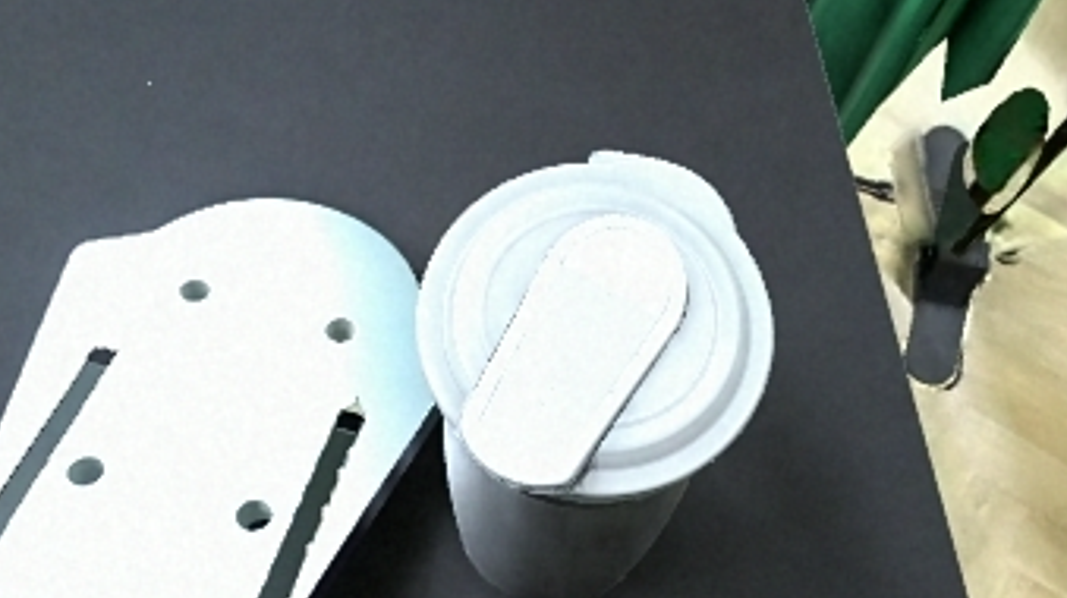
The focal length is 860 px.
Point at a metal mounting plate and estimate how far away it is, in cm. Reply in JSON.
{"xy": [209, 417], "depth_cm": 37.5}
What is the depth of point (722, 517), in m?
0.438
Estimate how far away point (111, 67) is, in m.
0.481
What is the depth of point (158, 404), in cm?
37.4
